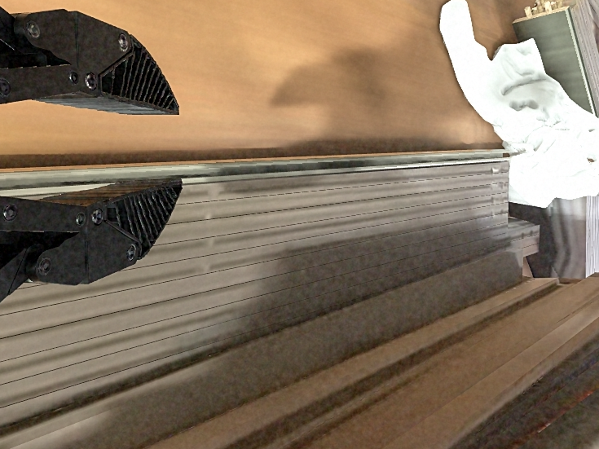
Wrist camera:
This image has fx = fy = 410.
Operator: how far sideways is the surface at (x=368, y=264) from the tool tip
I need it in inches. Number only. Count right as positive.
Robot: 4.2
Operator: From the jaws, how far left or right is the white cloth at (x=513, y=90) (inches)? Number only. Positive means right.
Robot: 11.0
Operator: I want to know the distance between the gripper fingertips and the surface at (x=508, y=253). I need it in inches. Number only.
Robot: 15.3
Operator: Tool frame: the white cloth at (x=513, y=90)'s up/down offset from the tool axis (inches)? Number only. Positive means up.
Robot: 2.6
Operator: find the forward offset of the white cloth at (x=513, y=90) from the fingertips along the approach axis
I need it in inches. Number only.
Robot: 13.1
Operator: Which way to the surface at (x=415, y=433) from the tool tip, left or right?
Robot: right
